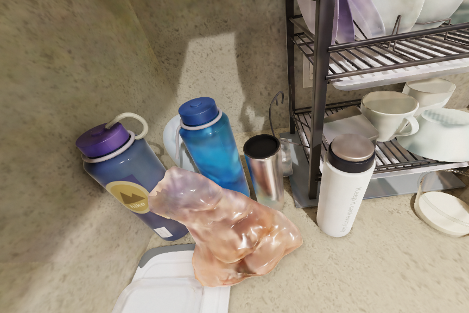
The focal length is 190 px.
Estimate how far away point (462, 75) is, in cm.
57.3
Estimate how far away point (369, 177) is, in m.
0.280
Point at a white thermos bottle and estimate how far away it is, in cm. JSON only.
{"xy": [333, 204], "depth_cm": 32.6}
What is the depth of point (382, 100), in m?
0.486
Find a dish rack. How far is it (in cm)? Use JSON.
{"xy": [323, 6], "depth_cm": 21.0}
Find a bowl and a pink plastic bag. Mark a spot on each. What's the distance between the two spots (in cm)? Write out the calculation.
Bowl: at (442, 142), depth ≈ 37.3 cm
Pink plastic bag: at (256, 235), depth ≈ 35.6 cm
Offset in the image plane ≈ 40.6 cm
Depth offset = 37.3 − 35.6 = 1.7 cm
Total distance = √(offset in the image plane² + depth offset²) = √(40.6² + 1.7²) = 40.6 cm
